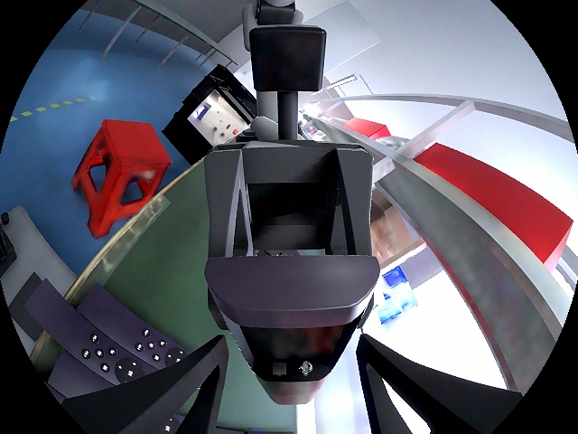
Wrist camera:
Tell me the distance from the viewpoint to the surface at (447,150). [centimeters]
Roughly 53.2 centimeters.
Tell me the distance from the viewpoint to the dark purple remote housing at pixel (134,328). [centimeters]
Roughly 15.2 centimeters.
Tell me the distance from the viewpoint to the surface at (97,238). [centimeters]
Roughly 73.0 centimeters.
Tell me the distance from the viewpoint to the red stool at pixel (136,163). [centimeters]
Roughly 68.6 centimeters.
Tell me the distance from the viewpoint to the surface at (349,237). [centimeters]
Roughly 7.0 centimeters.
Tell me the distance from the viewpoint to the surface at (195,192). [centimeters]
Roughly 41.0 centimeters.
